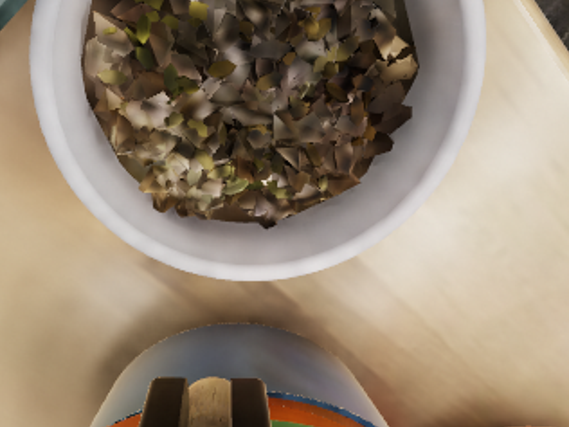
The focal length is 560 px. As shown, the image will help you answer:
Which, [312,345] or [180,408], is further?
[312,345]

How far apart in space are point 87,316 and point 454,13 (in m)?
0.14

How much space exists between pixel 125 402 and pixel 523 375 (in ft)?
0.48

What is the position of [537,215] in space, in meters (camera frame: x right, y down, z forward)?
(0.078, 0.001, 0.185)

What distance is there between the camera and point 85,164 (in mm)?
111

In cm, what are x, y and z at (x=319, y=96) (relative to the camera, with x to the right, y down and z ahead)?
(0.7, -2.4, 11.9)

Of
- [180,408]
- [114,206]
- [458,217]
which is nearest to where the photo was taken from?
[180,408]

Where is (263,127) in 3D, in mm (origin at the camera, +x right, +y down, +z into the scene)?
(-4, -18, 117)

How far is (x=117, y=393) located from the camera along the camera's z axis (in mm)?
168

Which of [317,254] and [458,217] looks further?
[458,217]

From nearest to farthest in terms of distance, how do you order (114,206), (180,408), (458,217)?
(180,408)
(114,206)
(458,217)

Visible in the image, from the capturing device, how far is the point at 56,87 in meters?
0.10

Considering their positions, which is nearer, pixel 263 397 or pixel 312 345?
pixel 263 397

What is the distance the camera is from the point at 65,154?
4.15 inches

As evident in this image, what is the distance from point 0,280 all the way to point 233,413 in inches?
4.78

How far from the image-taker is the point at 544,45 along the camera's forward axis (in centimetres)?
16.3

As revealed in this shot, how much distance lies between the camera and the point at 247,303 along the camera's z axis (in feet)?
0.62

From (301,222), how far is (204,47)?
1.77 inches

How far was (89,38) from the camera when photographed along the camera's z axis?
116 mm

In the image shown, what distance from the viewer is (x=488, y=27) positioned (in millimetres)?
160

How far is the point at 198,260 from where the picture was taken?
119 millimetres

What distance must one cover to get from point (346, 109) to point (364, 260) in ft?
0.25

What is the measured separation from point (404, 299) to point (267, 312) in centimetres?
4.7
